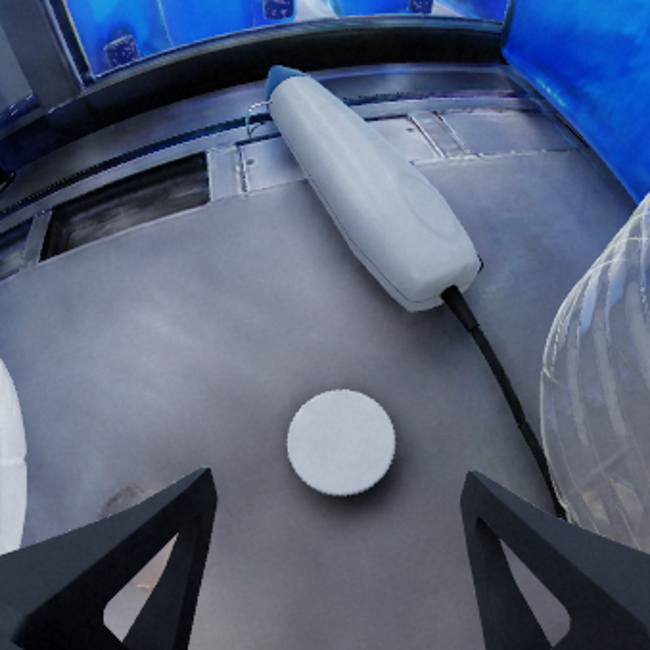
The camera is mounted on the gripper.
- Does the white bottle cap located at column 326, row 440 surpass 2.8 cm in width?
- yes
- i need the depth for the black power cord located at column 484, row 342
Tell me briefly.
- The camera is 15.7 cm from the black power cord located at column 484, row 342.
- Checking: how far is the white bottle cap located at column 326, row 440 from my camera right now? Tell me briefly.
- Maybe 14.9 cm.
